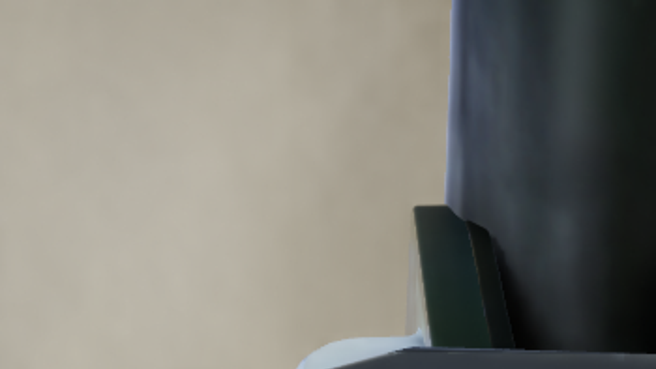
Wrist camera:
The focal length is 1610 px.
Depth to the spot at pixel (424, 169), please.
1) 109.0 cm 2) 68.7 cm 3) 43.2 cm 4) 27.2 cm
=> 3
How far into the scene is the spot at pixel (295, 323), counting from the camera?
1) 44.2 cm 2) 76.0 cm 3) 130.7 cm
=> 1
Compute the norm of the vector from the spot at pixel (424, 169) to the spot at pixel (259, 109).
1) 4.8 cm 2) 10.1 cm 3) 21.2 cm 4) 44.7 cm
=> 1
Give me the range from the camera to the spot at pixel (525, 238).
1) 15.8 cm 2) 28.5 cm
=> 1
How far does the camera sit from the spot at pixel (402, 38)?
1) 19.4 cm 2) 42.0 cm
=> 2
distance camera the spot at pixel (259, 302)
1) 29.7 cm 2) 43.9 cm
=> 2
Say the depth of the spot at pixel (510, 293).
1) 28.2 cm 2) 16.0 cm 3) 49.8 cm 4) 87.9 cm
=> 2
